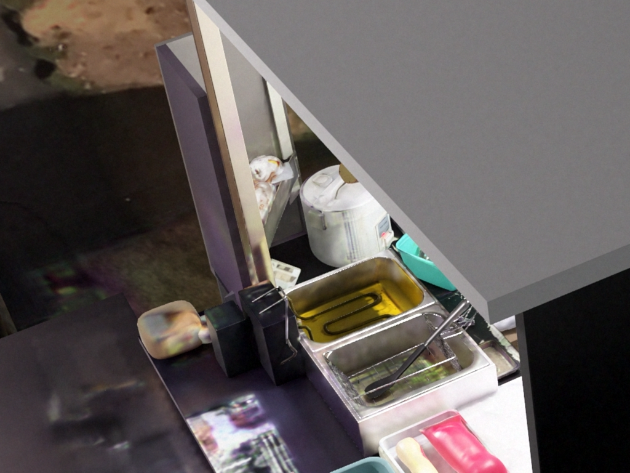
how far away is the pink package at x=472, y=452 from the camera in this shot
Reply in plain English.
It's 3.30m away.

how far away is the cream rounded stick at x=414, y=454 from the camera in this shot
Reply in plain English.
It's 3.37m away.

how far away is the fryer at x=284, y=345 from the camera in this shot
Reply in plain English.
It's 3.70m away.

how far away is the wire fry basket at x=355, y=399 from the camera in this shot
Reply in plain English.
It's 3.51m away.

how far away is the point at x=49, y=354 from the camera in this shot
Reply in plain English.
It's 4.06m away.

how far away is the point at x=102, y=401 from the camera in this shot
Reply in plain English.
It's 3.87m away.

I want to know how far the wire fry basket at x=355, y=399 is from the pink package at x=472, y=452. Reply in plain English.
Around 0.34m.

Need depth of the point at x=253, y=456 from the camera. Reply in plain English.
Roughly 3.56m from the viewpoint.

